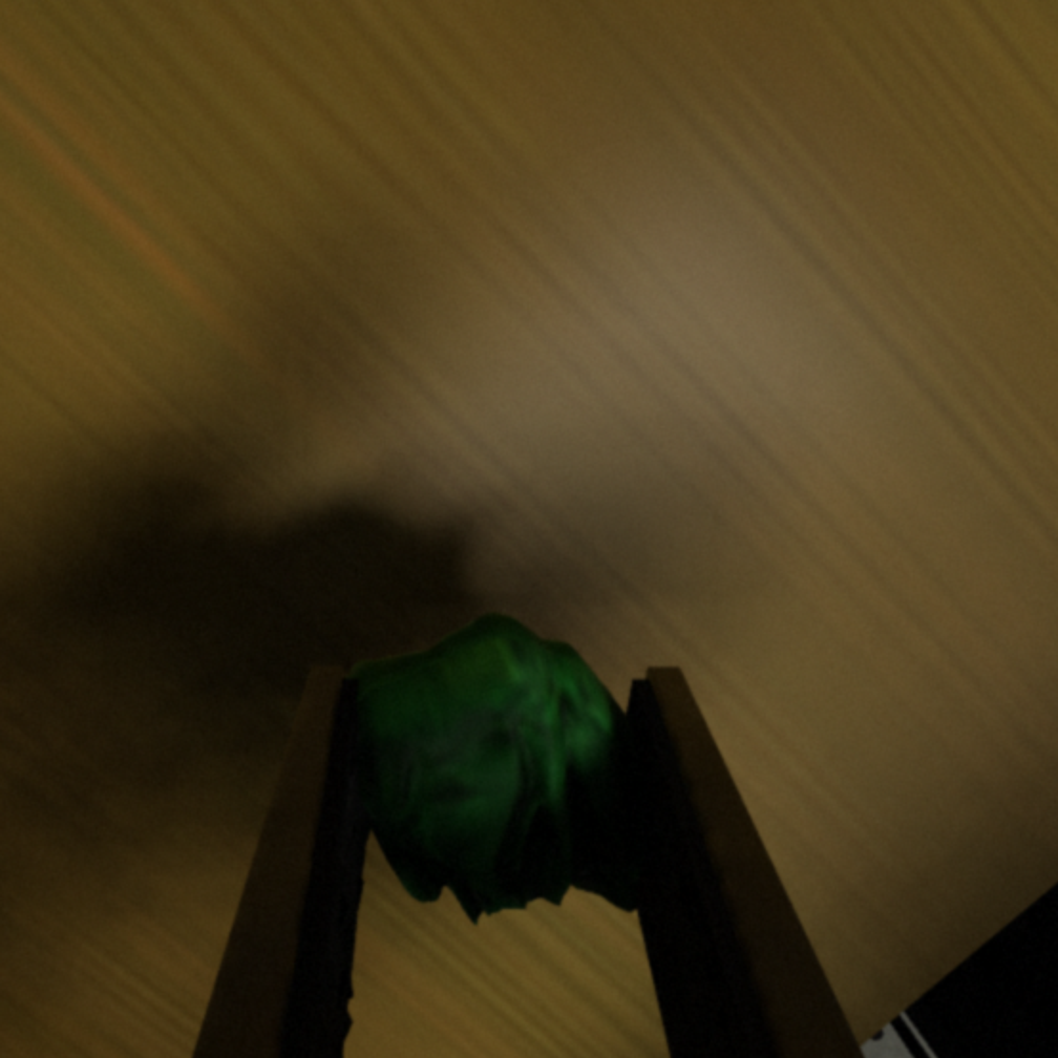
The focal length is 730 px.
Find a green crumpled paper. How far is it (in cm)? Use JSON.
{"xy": [466, 799], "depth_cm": 8.3}
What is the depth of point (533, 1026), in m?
0.169
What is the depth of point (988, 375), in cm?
14.8
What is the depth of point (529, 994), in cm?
16.8
